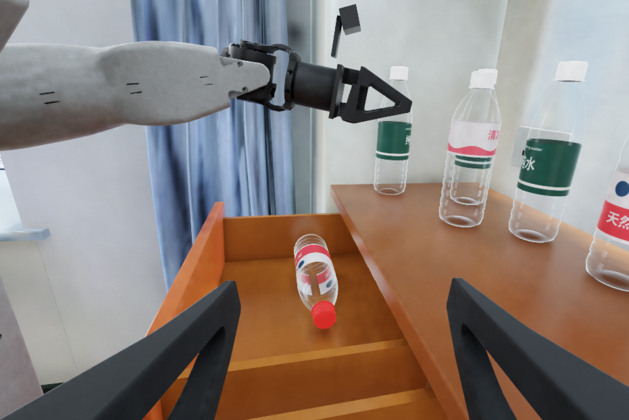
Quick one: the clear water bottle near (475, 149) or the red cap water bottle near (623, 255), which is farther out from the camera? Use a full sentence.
Depth comparison of the red cap water bottle near (623, 255) and the clear water bottle near (475, 149): the farther is the clear water bottle.
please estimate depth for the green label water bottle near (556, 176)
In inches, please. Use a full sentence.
The green label water bottle near (556, 176) is at a depth of 15.9in.
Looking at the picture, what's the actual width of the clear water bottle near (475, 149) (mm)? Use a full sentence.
The clear water bottle near (475, 149) has a width of 63mm.
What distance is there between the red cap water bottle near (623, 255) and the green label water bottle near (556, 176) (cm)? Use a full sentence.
Taking depth into account, the red cap water bottle near (623, 255) and the green label water bottle near (556, 176) are 12.1cm apart.
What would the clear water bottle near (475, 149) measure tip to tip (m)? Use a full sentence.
The true length of the clear water bottle near (475, 149), not its pixel size, is 0.190m.
